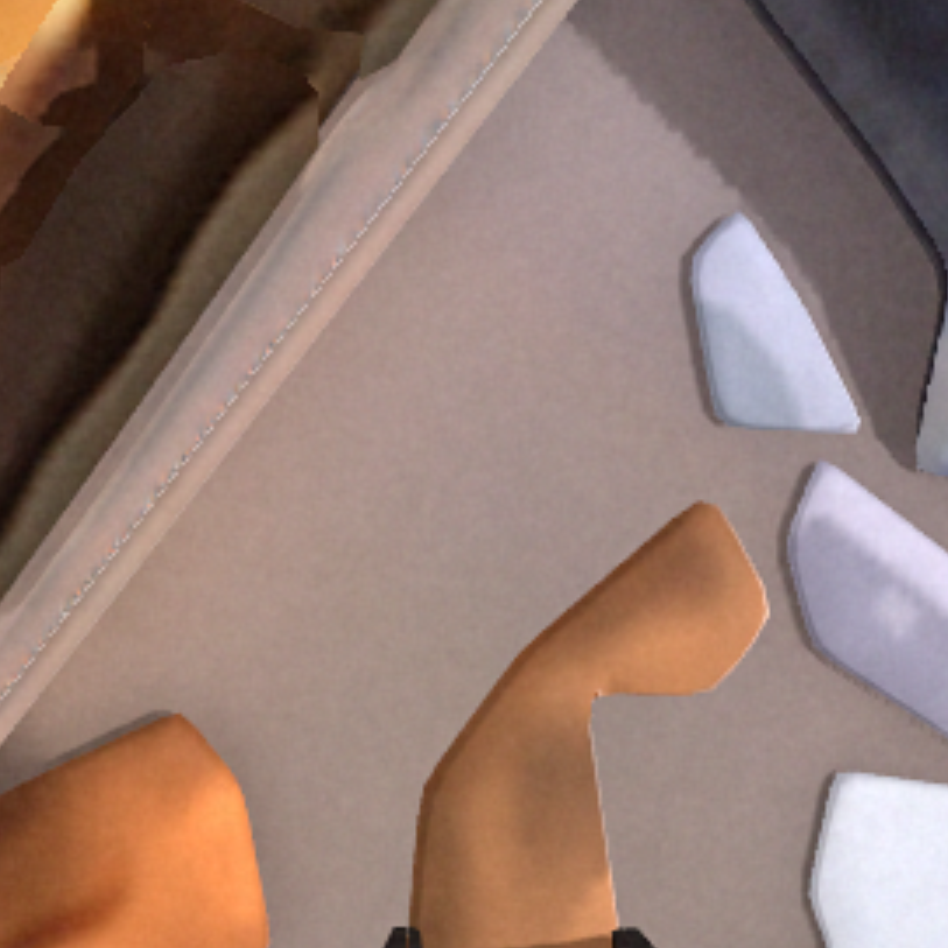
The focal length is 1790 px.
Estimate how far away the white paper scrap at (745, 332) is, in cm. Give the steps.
Real span ≈ 2.6 cm
Edge pixels: (702, 245), (794, 429)
Span in pixels = √((794 - 702)² + (429 - 245)²) = 206 px
Distance from the camera = focal length × real span / span in pixels = 1790 × 2.6 / 206 = 22.6 cm
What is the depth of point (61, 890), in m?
0.229
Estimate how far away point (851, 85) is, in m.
0.196
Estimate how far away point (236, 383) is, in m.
0.169
